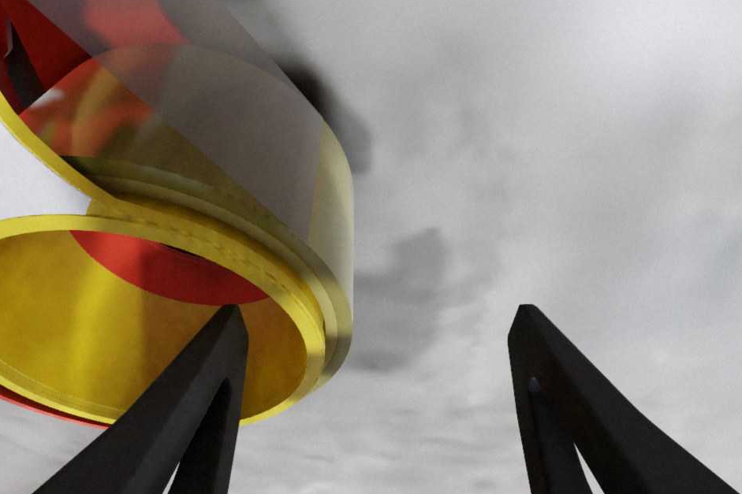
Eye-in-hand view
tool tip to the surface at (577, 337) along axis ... 5.2 cm
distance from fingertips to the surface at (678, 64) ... 10.2 cm
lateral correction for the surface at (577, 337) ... right
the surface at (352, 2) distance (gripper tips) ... 7.4 cm
